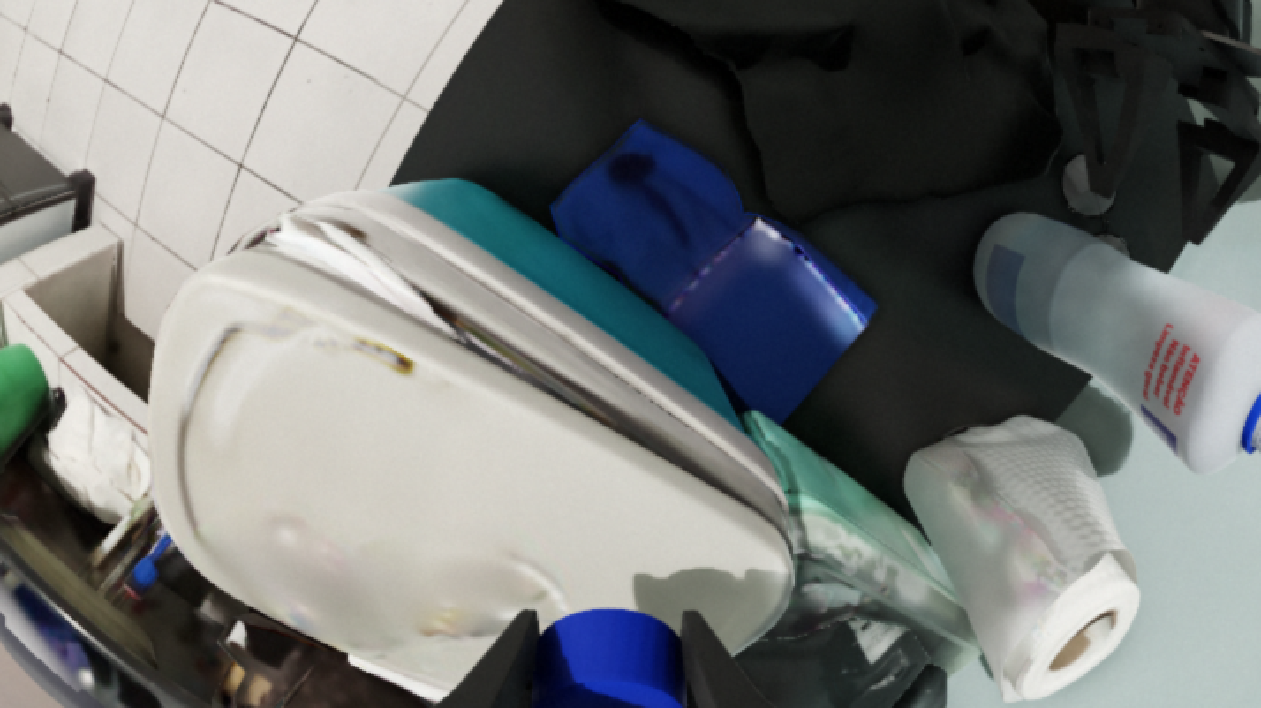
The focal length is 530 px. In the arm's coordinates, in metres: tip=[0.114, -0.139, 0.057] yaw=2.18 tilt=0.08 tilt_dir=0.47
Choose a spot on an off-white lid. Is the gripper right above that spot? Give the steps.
Off-white lid: pixel (324, 394)
Spot straight below the gripper: (614, 507)
Offset right in the picture ≈ -0.074 m
Offset up in the picture ≈ 0.038 m
Picture right, in the arm's axes = (cos(yaw), sin(yaw)) = (cos(2.18), sin(2.18)) = (-0.572, 0.820)
Picture up, in the arm's axes = (-sin(yaw), cos(yaw)) = (-0.820, -0.572)
Move = offset right × picture right + offset up × picture up = -0.074 × (-0.572, 0.820) + 0.038 × (-0.820, -0.572) = (0.011, -0.082) m
Target = tip + move = (0.114, -0.139) + (0.011, -0.082) = (0.125, -0.221) m
Length of the move = √(0.011² + (-0.082)²) = 0.083 m
Lined up (within 0.02 m)? 0.083 ≥ 0.02, so no
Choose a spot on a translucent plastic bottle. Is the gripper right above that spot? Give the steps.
Translucent plastic bottle: pixel (1090, 297)
Spot straight below the gripper: (614, 507)
Offset right in the picture ≈ 0.249 m
Offset up in the picture ≈ 0.051 m
Picture right, in the arm's axes = (cos(yaw), sin(yaw)) = (cos(2.18), sin(2.18)) = (-0.572, 0.820)
Picture up, in the arm's axes = (-sin(yaw), cos(yaw)) = (-0.820, -0.572)
Move = offset right × picture right + offset up × picture up = 0.249 × (-0.572, 0.820) + 0.051 × (-0.820, -0.572) = (-0.184, 0.175) m
Target = tip + move = (0.114, -0.139) + (-0.184, 0.175) = (-0.070, 0.036) m
Length of the move = √((-0.184)² + 0.175²) = 0.254 m
Lined up (within 0.02 m)? 0.254 ≥ 0.02, so no
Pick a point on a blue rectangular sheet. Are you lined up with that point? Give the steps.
Blue rectangular sheet: pixel (739, 281)
Spot straight below the gripper: (614, 507)
Offset right in the picture ≈ 0.072 m
Offset up in the picture ≈ 0.010 m
Picture right, in the arm's axes = (cos(yaw), sin(yaw)) = (cos(2.18), sin(2.18)) = (-0.572, 0.820)
Picture up, in the arm's axes = (-sin(yaw), cos(yaw)) = (-0.820, -0.572)
Move = offset right × picture right + offset up × picture up = 0.072 × (-0.572, 0.820) + 0.010 × (-0.820, -0.572) = (-0.049, 0.053) m
Target = tip + move = (0.114, -0.139) + (-0.049, 0.053) = (0.065, -0.086) m
Length of the move = √((-0.049)² + 0.053²) = 0.072 m
Lined up (within 0.02 m)? 0.072 ≥ 0.02, so no
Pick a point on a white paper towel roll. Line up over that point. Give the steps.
White paper towel roll: pixel (1016, 553)
Spot straight below the gripper: (614, 507)
Offset right in the picture ≈ 0.235 m
Offset up in the picture ≈ -0.098 m
Picture right, in the arm's axes = (cos(yaw), sin(yaw)) = (cos(2.18), sin(2.18)) = (-0.572, 0.820)
Picture up, in the arm's axes = (-sin(yaw), cos(yaw)) = (-0.820, -0.572)
Move = offset right × picture right + offset up × picture up = 0.235 × (-0.572, 0.820) + (-0.098) × (-0.820, -0.572) = (-0.054, 0.249) m
Target = tip + move = (0.114, -0.139) + (-0.054, 0.249) = (0.060, 0.110) m
Length of the move = √((-0.054)² + 0.249²) = 0.255 m
Lined up already (within 0.02 m)? 0.255 ≥ 0.02, so no
